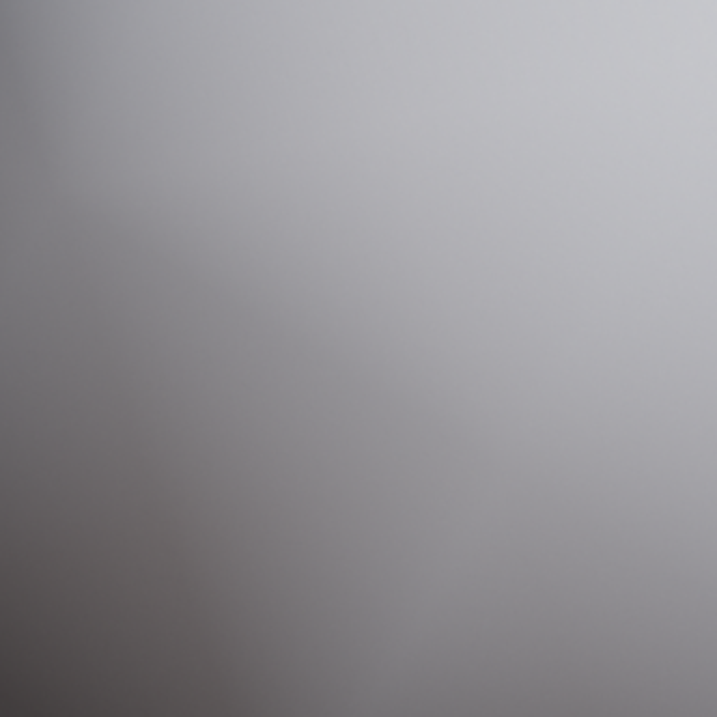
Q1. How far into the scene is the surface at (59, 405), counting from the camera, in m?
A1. 1.71 meters

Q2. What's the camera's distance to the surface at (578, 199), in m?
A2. 1.65 meters

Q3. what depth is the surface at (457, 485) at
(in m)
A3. 1.69 meters

